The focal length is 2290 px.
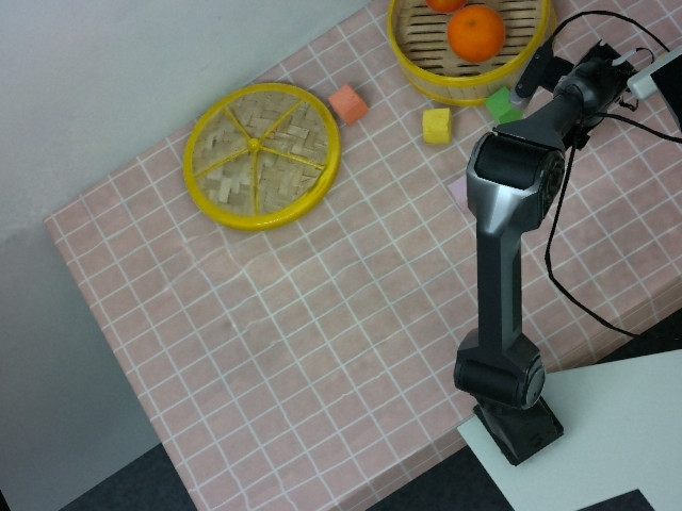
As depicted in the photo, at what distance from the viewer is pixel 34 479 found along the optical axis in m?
3.687

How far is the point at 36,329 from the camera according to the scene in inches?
132.45

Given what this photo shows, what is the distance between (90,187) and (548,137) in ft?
2.705

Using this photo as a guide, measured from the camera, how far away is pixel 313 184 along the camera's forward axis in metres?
3.054

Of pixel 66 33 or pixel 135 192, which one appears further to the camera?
pixel 135 192

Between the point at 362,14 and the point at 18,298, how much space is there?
64.2cm

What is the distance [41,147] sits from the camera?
3.043 m

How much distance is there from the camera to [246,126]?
310.4 cm

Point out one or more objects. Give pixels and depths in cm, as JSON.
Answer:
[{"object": "orange fruit", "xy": [477, 22], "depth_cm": 302.1}, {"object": "coral cube", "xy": [347, 112], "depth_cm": 307.5}, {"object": "steamer lid", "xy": [268, 135], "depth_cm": 308.6}, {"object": "yellow cube", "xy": [434, 121], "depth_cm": 303.1}]

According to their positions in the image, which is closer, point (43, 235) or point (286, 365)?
point (286, 365)

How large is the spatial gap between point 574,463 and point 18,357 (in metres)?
0.963

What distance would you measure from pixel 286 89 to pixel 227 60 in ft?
0.296

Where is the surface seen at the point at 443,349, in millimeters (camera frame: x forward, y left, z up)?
(2923, -132, -121)

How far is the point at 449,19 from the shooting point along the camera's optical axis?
310.4 cm

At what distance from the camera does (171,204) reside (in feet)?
10.230

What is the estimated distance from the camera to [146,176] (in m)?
3.147

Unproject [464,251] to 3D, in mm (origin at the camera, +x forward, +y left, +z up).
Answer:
(2976, -160, 5)
